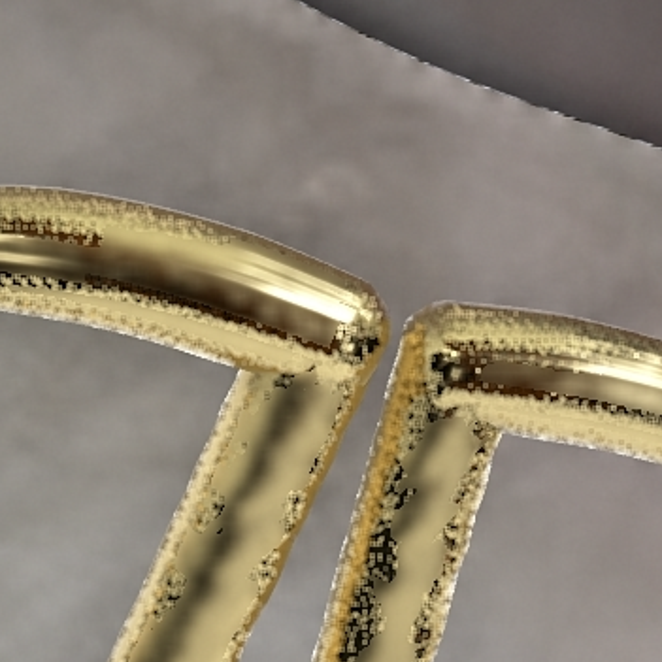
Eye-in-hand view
Depth estimate for the gold handled scissors at (191, 634), please.
[a] 8.6cm
[b] 3.1cm
[c] 5.2cm
[d] 14.4cm
=> a
what depth is the spot at (232, 206) at
[a] 12.9cm
[b] 32.1cm
[c] 20.3cm
=> a
Is the spot at (421, 576) set back farther from the camera than the spot at (530, 468)?
[a] No
[b] Yes
=> a
Depth check: which is nearer the camera, the spot at (566, 351) or the spot at (376, 34)?
[a] the spot at (376, 34)
[b] the spot at (566, 351)
=> b
